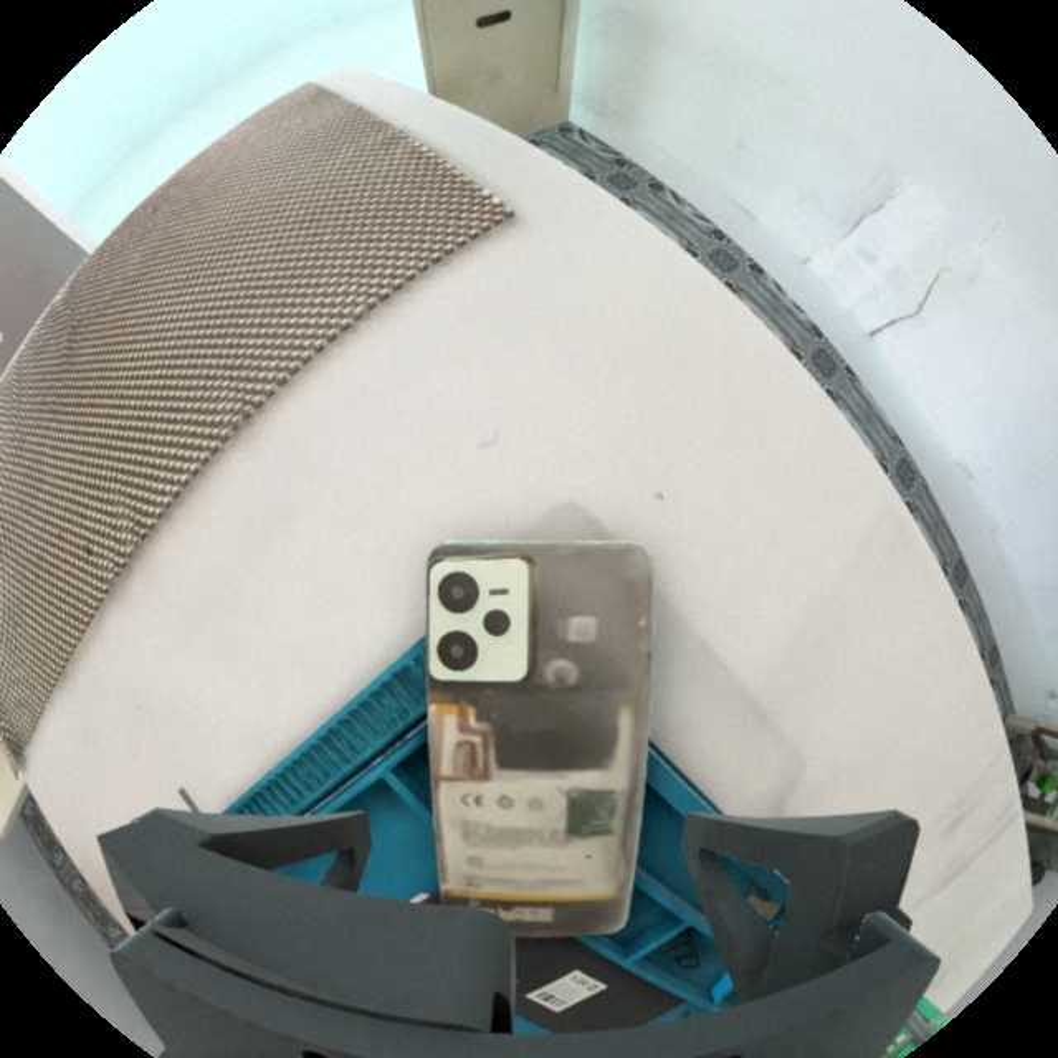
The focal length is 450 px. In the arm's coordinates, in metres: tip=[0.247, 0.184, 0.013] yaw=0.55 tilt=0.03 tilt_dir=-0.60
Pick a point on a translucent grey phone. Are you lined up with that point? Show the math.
Translucent grey phone: at (539, 660)
Where the gripper would land: (526, 810)
Gap right in the image ~ 0.004 m
Gap up in the image ~ 0.056 m
Image right, in the arm's axes = (cos(yaw), sin(yaw)) = (cos(0.55), sin(0.55)) = (0.853, 0.523)
Image up, in the arm's axes = (-sin(yaw), cos(yaw)) = (-0.523, 0.853)
Move = gap right * image right + gap up * image up = 0.004 * (0.853, 0.523) + 0.056 * (-0.523, 0.853) = (-0.026, 0.050) m
New position = tip + move = (0.247, 0.184) + (-0.026, 0.050) = (0.221, 0.234) m
Length of the move = sqrt((-0.026)**2 + 0.050**2) = 0.056 m
Lined up (within 0.02 m)? 0.056 >= 0.02, so no
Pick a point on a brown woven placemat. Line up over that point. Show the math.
Brown woven placemat: at (118, 333)
Where the gripper would land: (526, 810)
Gap right in the image ~ -0.262 m
Gap up in the image ~ 0.227 m
Image right, in the arm's axes = (cos(yaw), sin(yaw)) = (cos(0.55), sin(0.55)) = (0.853, 0.523)
Image up, in the arm's axes = (-sin(yaw), cos(yaw)) = (-0.523, 0.853)
Move = gap right * image right + gap up * image up = -0.262 * (0.853, 0.523) + 0.227 * (-0.523, 0.853) = (-0.342, 0.057) m
New position = tip + move = (0.247, 0.184) + (-0.342, 0.057) = (-0.095, 0.241) m
Length of the move = sqrt((-0.342)**2 + 0.057**2) = 0.347 m
Lined up before the move (within 0.02 m)? 0.347 >= 0.02, so no
